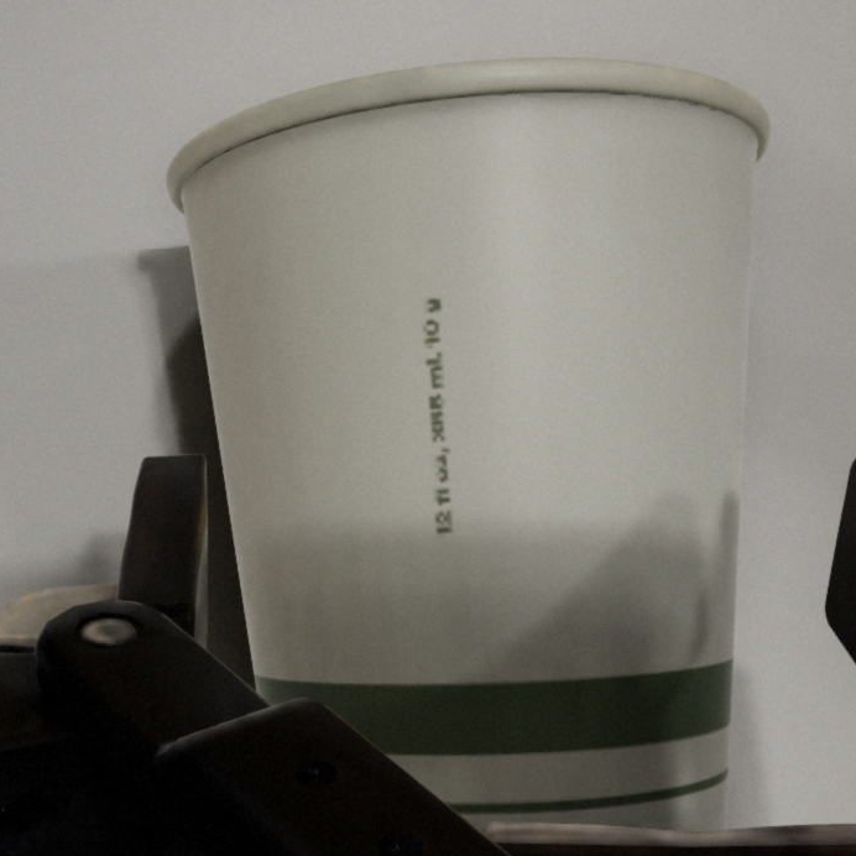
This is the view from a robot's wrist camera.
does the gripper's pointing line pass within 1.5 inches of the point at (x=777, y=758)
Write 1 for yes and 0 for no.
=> 0
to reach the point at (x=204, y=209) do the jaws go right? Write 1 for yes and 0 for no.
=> 0
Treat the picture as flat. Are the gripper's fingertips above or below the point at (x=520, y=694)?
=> Above.
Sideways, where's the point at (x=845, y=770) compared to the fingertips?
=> Right: 2.7 inches.
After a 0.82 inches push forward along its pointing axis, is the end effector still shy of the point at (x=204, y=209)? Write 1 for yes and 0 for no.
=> 1
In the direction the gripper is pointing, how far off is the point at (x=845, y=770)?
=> 1.7 inches.
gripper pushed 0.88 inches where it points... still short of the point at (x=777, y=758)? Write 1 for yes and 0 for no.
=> 1
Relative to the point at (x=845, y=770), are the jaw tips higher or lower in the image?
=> Higher.
